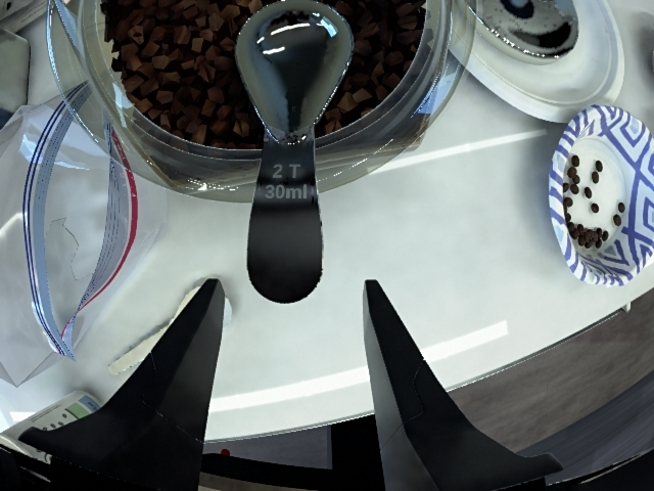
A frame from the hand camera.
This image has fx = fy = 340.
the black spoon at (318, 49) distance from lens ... 0.128 m
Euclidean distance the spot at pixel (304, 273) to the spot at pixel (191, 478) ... 0.080 m
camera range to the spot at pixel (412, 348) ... 0.085 m
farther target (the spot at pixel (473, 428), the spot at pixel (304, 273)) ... The spot at pixel (304, 273)
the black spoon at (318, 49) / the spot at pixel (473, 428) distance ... 0.146 m
